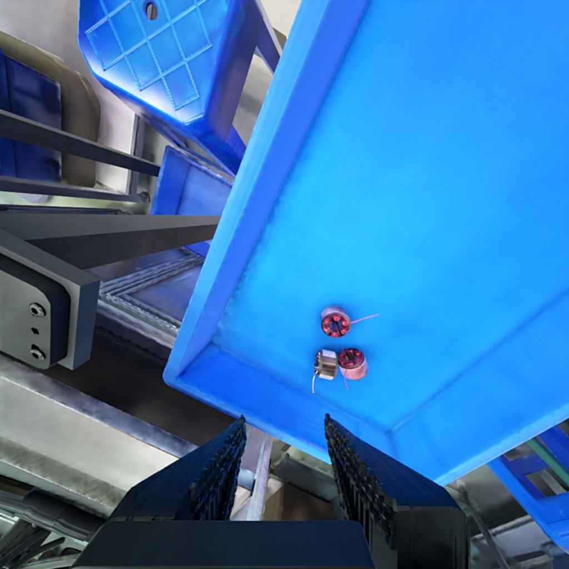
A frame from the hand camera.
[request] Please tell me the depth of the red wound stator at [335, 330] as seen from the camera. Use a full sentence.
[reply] From the lens, the red wound stator at [335, 330] is about 0.231 m away.
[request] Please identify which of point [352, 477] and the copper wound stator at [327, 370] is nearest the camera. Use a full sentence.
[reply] When point [352, 477] and the copper wound stator at [327, 370] are compared by distance to the camera, the closer is point [352, 477].
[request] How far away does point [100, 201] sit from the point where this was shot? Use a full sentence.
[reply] Point [100, 201] has a depth from the camera of 0.951 m.
